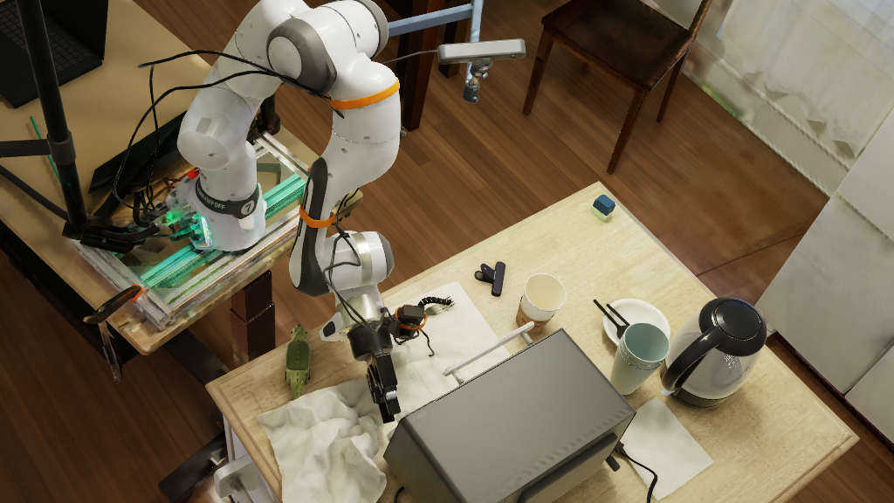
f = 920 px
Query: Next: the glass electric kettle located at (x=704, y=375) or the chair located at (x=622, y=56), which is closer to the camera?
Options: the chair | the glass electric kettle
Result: the glass electric kettle
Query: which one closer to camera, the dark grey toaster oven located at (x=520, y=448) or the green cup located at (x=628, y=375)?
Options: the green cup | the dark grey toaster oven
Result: the dark grey toaster oven
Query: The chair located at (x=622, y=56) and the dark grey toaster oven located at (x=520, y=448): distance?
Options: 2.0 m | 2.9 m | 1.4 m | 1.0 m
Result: 2.0 m
